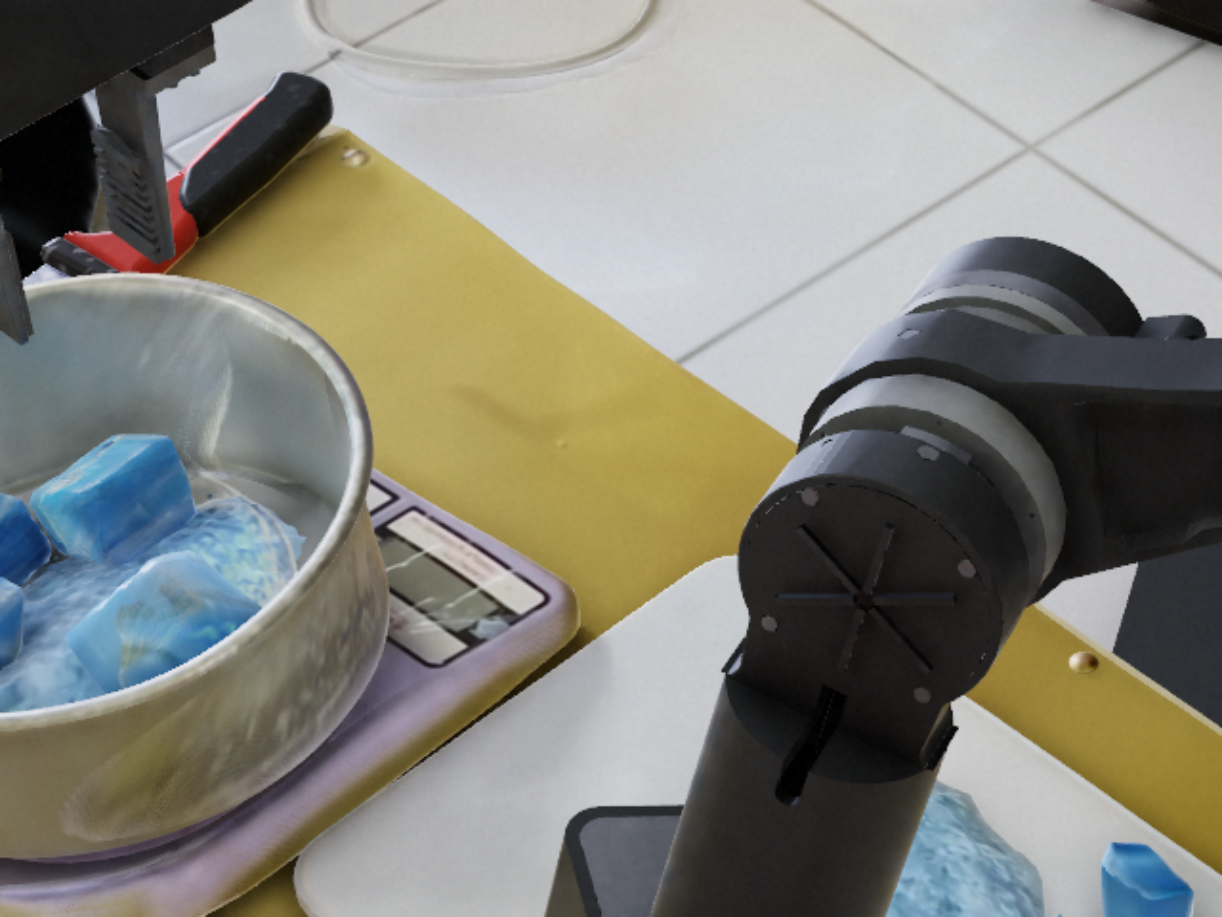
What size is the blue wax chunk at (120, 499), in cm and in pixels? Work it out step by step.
True size ≈ 4.9 cm
Opposite edges: (55, 546), (179, 459)
Size in the image = √((179 - 55)² + (546 - 459)²) = 151 px
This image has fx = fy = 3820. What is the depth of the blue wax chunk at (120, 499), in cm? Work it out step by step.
Depth = focal length · true size / size in the image = 3820 · 4.9 / 151 = 124.0 cm
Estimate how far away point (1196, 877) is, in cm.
113.7
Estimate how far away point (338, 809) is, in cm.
118.7
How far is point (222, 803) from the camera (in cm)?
114.3
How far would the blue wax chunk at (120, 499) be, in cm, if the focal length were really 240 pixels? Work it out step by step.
Depth = focal length · true size / size in the image = 240 · 4.9 / 151 = 7.8 cm
